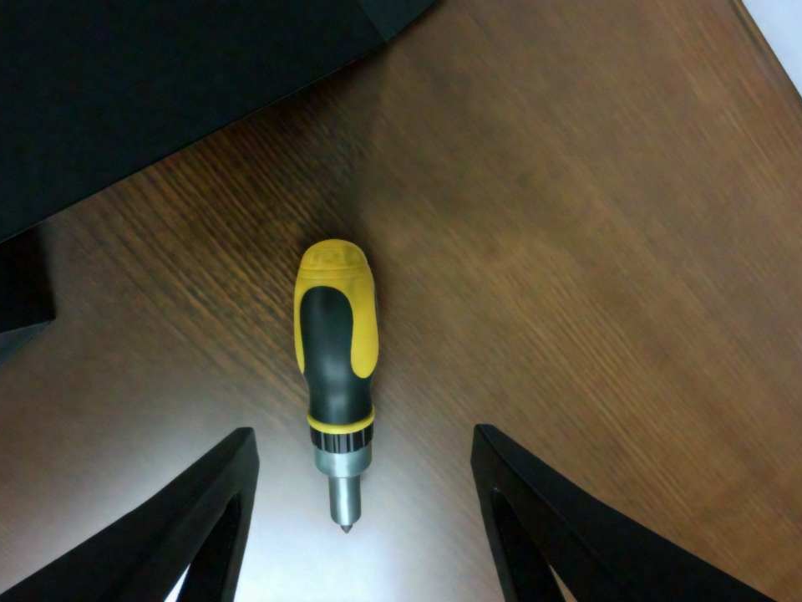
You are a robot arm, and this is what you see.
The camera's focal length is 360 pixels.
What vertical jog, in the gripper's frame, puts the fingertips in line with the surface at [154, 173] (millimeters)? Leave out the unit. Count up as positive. +65
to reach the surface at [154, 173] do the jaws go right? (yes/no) no
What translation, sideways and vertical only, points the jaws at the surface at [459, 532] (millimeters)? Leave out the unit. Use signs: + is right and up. +45, -85
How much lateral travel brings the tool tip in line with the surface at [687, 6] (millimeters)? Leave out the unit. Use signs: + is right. +126
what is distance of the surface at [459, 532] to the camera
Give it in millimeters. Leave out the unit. 160
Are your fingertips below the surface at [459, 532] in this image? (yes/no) no
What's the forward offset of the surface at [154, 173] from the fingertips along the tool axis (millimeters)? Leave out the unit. 67
